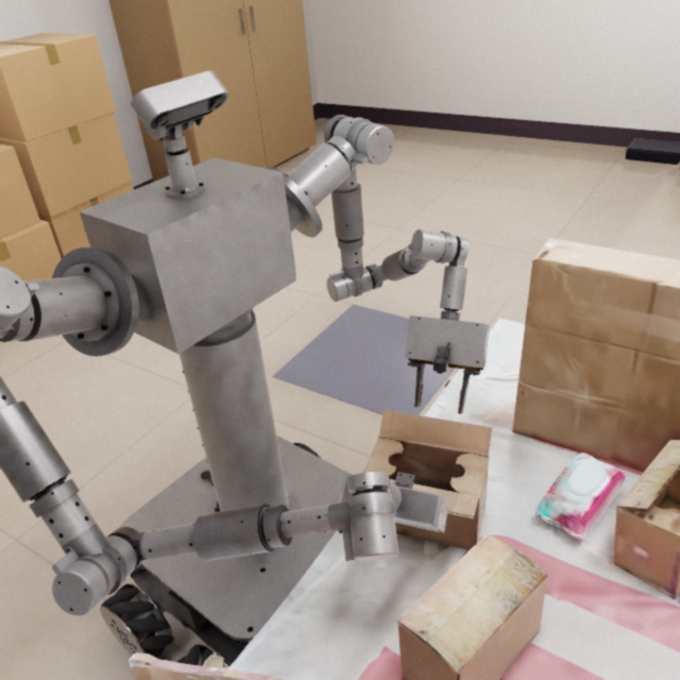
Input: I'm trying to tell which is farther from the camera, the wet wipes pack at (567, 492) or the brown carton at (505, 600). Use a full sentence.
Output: Between the wet wipes pack at (567, 492) and the brown carton at (505, 600), the one lying at greater depth is the wet wipes pack.
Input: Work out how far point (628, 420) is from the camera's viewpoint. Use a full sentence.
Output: The camera is separated from point (628, 420) by 1.26 m.
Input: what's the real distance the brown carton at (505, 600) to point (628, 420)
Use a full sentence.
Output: distance from the brown carton at (505, 600) to point (628, 420) is roughly 0.51 m
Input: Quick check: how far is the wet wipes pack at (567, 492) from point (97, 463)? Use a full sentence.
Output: The straight-line distance between the wet wipes pack at (567, 492) and point (97, 463) is 1.59 m.
